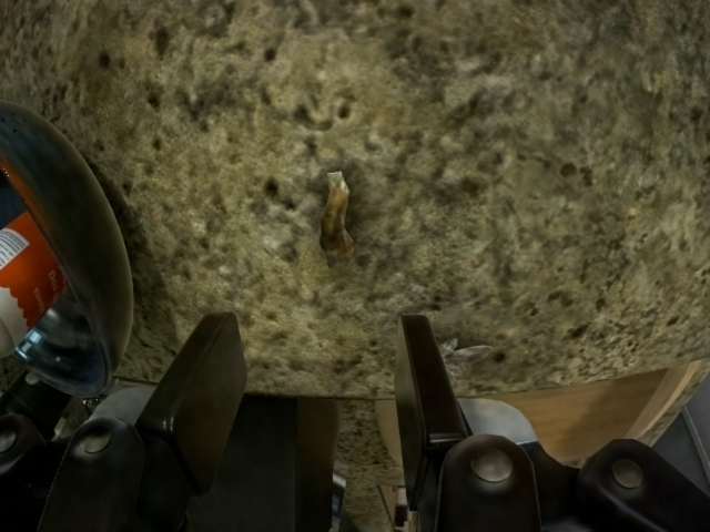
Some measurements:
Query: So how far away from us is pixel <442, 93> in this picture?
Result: Roughly 116 millimeters.
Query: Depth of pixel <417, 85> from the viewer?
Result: Roughly 116 millimeters.
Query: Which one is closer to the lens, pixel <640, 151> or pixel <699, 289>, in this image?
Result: It's pixel <640, 151>.
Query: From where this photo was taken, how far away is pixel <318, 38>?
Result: 110 millimeters or so.
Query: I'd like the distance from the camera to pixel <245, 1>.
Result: Pixel <245, 1> sits about 103 millimeters away.
